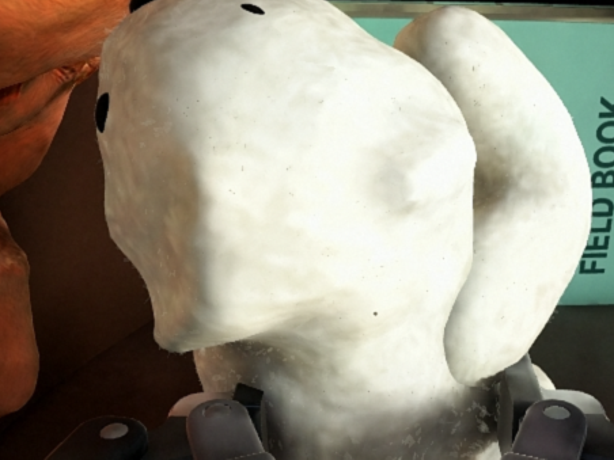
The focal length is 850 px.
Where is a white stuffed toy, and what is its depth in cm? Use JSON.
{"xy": [271, 219], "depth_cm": 14.0}
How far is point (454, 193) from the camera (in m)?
0.152
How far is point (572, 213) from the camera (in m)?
0.189
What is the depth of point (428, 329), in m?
0.172
